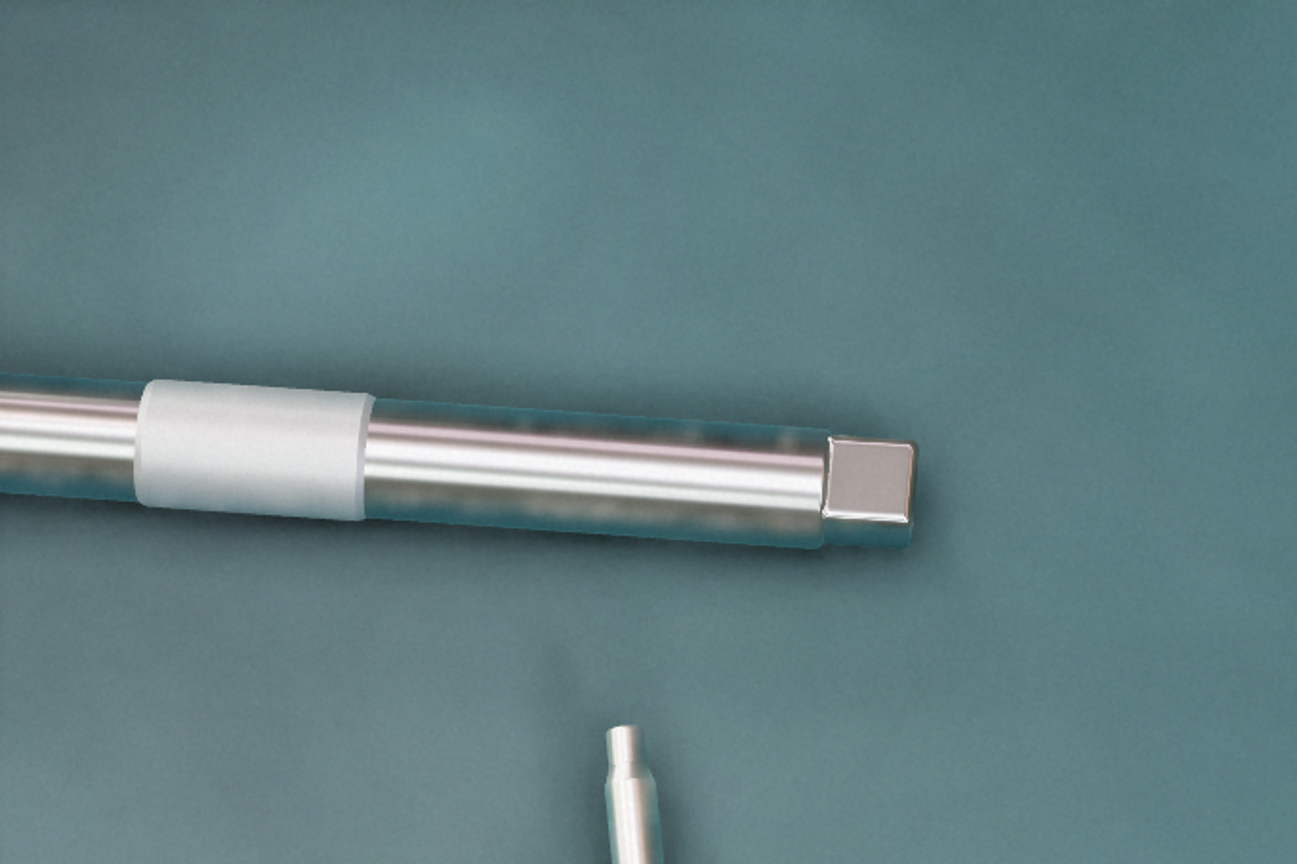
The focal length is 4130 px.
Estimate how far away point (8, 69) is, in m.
0.447
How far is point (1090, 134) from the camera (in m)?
0.444
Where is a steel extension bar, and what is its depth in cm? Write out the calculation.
Pixel: (588, 451)
Opposite edges: (448, 524), (456, 404)
Size in pixels = √((456 - 448)² + (524 - 404)²) = 120 px
Physical size ≈ 1.2 cm
Distance from the camera = focal length · physical size / size in pixels = 4130 · 1.2 / 120 = 41.3 cm
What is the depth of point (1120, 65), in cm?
44.6
